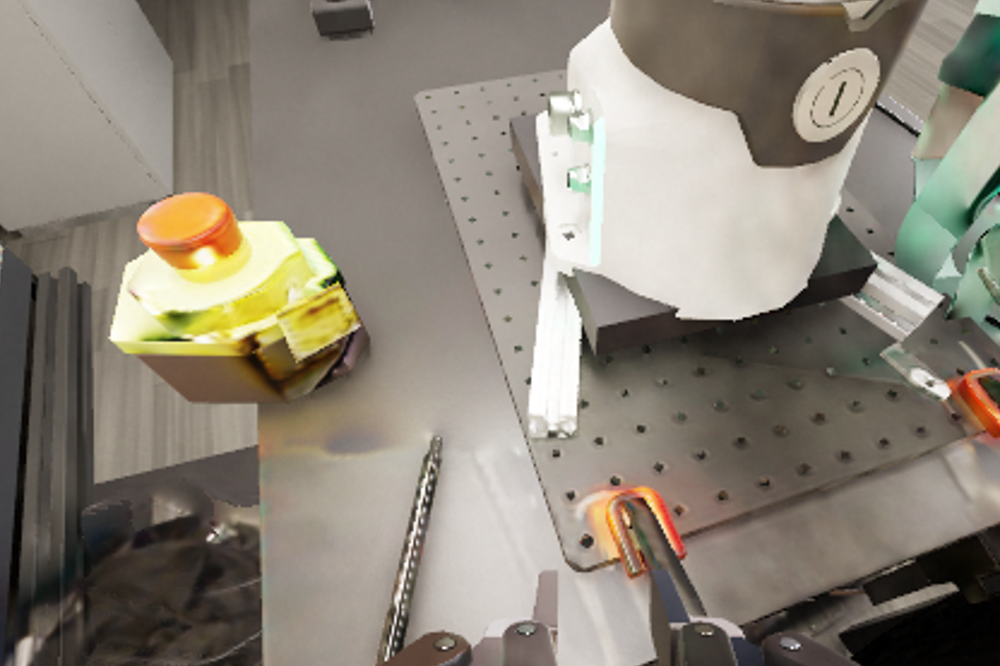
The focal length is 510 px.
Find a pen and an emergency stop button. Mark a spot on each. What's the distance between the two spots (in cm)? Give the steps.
Pen: at (421, 508), depth ≈ 26.8 cm
Emergency stop button: at (188, 308), depth ≈ 25.0 cm
Offset in the image plane ≈ 14.8 cm
Depth offset = 26.8 − 25.0 = 1.8 cm
Distance = √(offset in the image plane² + depth offset²) = √(14.8² + 1.8²) = 14.9 cm
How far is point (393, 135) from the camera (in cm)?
47.2
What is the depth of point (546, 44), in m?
0.572
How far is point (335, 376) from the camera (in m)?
0.319
